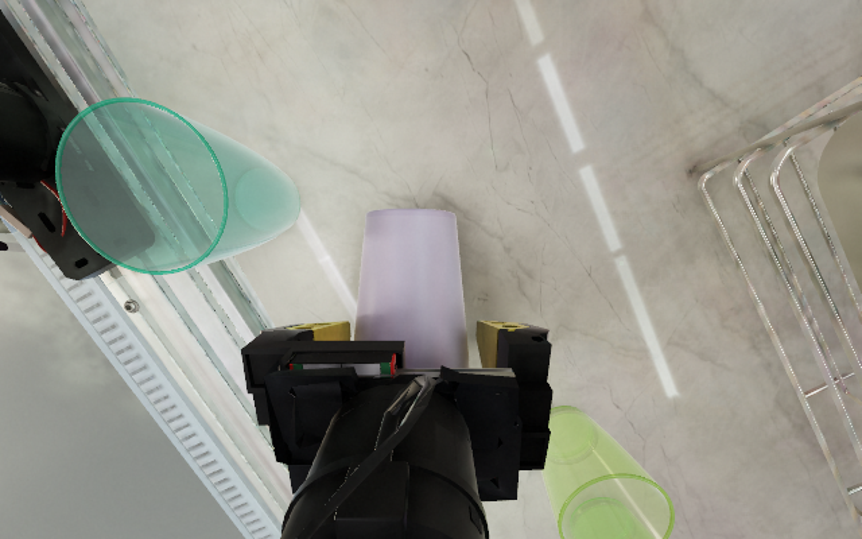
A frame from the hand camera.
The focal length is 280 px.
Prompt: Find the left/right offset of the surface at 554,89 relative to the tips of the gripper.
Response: 102 mm to the right

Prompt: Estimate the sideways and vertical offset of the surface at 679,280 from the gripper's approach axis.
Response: 215 mm to the right, 27 mm up

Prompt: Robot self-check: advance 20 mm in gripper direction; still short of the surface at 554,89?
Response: yep

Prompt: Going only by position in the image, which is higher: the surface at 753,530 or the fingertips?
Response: the fingertips

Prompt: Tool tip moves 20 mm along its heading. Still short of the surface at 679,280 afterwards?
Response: yep

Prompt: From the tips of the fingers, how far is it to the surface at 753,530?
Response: about 396 mm

